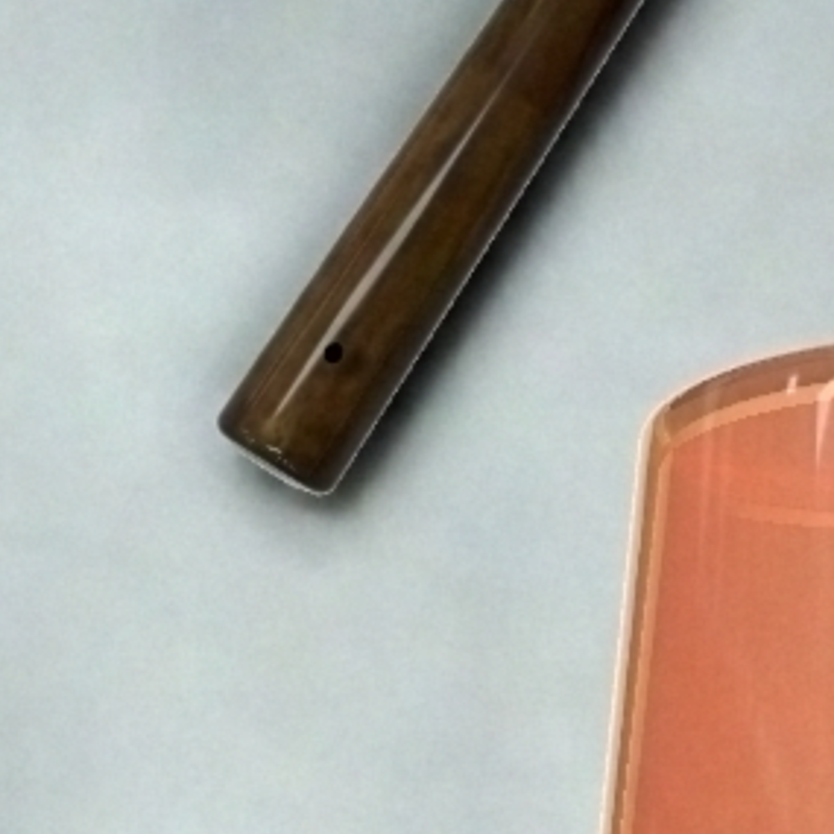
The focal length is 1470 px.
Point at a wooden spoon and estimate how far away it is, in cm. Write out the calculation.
Pixel: (522, 83)
Edges: (408, 134), (514, 202)
Apparent size = sqrt((514 - 408)^2 + (202 - 134)^2) = 126 px
Actual size: about 1.5 cm
Distance from the camera = focal length * actual size / apparent size = 1470 * 1.5 / 126 = 17.5 cm
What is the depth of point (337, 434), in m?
0.17
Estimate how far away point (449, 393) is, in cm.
18.6
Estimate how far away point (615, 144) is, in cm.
18.9
